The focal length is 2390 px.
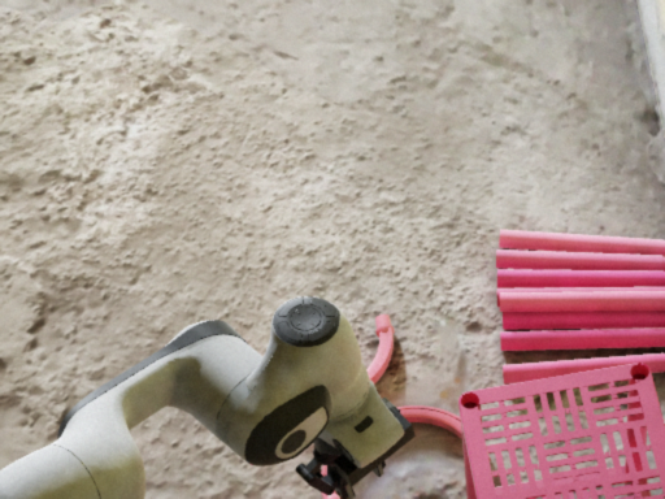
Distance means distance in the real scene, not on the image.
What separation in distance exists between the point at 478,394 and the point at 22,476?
683 mm

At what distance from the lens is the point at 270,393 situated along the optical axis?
2.46 m

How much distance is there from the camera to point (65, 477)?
2.29m

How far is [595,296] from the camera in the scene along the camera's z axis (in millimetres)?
3140

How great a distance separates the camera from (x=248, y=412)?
246.2 cm

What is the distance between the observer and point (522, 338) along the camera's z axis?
10.283 ft

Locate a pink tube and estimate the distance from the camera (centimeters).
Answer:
(602, 261), 319.0 centimeters

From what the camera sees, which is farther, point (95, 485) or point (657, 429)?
point (657, 429)

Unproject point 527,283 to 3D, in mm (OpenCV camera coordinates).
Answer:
(260, 46, 3187)

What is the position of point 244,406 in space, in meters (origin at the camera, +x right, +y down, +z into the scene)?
(-0.090, 0.161, 2.466)

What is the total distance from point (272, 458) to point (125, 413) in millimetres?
162

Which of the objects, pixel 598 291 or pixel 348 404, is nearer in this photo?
pixel 348 404

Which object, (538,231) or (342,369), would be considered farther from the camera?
(538,231)

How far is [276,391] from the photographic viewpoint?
2461mm

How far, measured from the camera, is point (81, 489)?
228.9 centimetres

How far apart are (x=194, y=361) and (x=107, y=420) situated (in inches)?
6.12

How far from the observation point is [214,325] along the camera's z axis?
2.54 metres

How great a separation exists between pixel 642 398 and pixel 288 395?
1.626ft
